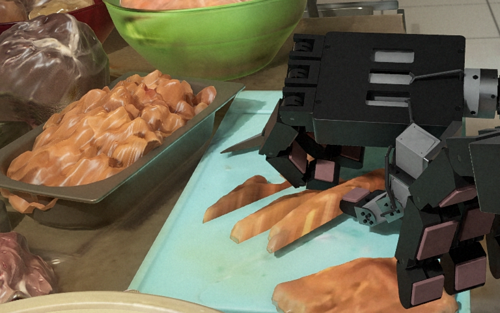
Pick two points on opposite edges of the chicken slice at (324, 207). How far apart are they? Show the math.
True span ~ 2.9 cm
Opposite edges: (317, 194), (331, 219)
Span in pixels = sqrt((331 - 317)**2 + (219 - 194)**2) = 29 px
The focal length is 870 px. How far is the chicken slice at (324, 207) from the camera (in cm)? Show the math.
Distance from the camera = focal length * true span / span in pixels = 870 * 2.9 / 29 = 87.0 cm
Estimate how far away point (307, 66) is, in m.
0.814
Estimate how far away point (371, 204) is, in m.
0.818
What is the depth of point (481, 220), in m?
0.576
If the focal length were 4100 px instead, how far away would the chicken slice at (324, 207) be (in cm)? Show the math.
Distance from the camera = focal length * true span / span in pixels = 4100 * 2.9 / 29 = 410.0 cm
